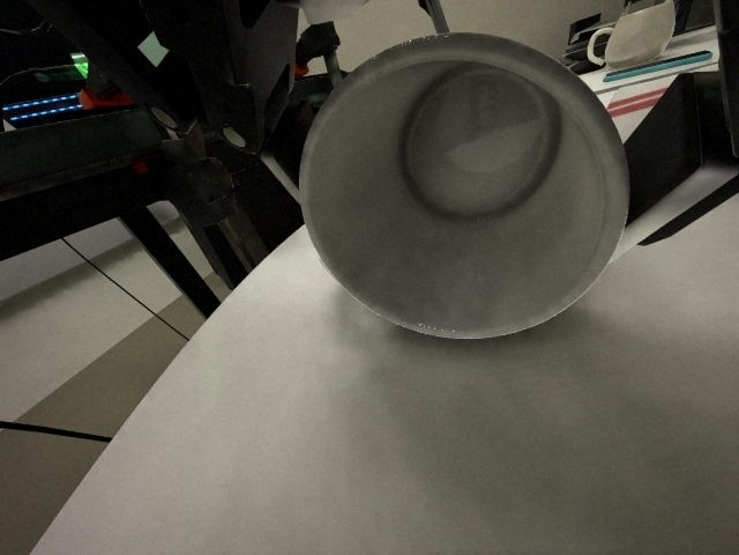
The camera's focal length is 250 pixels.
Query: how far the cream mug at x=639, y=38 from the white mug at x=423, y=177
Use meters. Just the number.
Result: 0.881
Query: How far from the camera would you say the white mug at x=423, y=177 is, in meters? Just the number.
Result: 0.147
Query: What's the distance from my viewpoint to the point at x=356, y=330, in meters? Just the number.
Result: 0.115
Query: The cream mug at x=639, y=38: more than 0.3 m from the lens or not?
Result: Yes.
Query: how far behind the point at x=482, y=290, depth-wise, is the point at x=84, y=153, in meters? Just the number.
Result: 0.071
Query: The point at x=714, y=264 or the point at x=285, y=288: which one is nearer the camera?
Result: point at x=714, y=264
